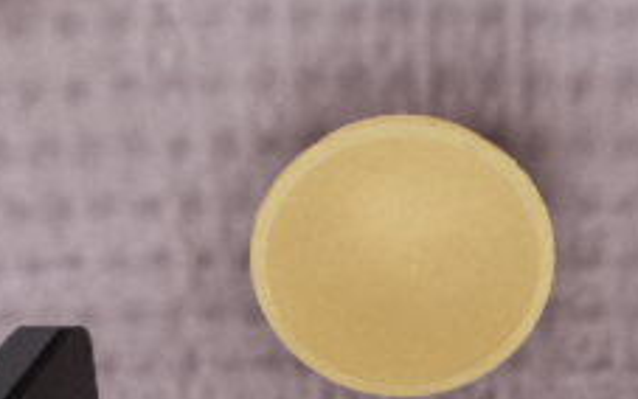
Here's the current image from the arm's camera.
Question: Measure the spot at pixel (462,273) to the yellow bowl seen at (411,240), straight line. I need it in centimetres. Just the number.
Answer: 1.1

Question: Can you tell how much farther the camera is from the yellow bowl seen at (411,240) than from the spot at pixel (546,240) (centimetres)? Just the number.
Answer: 2.2

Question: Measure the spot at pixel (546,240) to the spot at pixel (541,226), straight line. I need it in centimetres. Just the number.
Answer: 0.3

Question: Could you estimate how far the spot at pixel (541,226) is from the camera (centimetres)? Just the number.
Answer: 11.2

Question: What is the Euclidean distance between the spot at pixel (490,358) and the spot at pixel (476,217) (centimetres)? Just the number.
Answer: 2.4

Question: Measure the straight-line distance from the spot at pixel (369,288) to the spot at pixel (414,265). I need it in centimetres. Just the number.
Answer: 0.9

